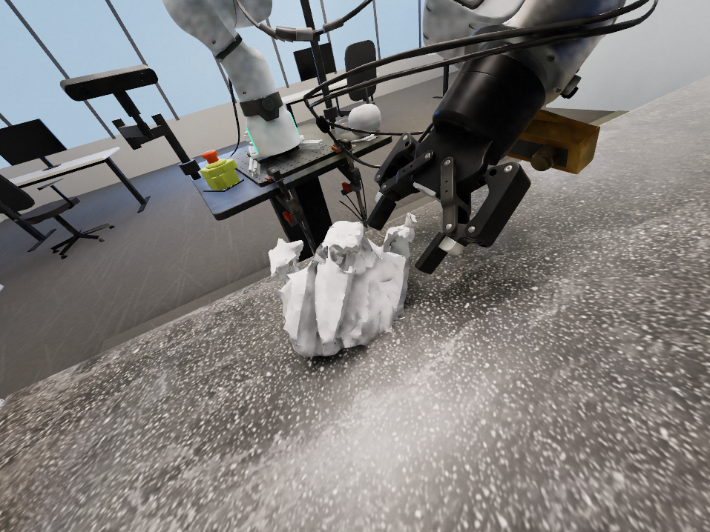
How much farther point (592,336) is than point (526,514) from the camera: 61mm.
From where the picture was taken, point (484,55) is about 171mm away.
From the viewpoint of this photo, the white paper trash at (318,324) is 185mm away.
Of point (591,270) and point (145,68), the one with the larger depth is point (145,68).
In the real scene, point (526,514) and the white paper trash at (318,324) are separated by 156mm, point to point.
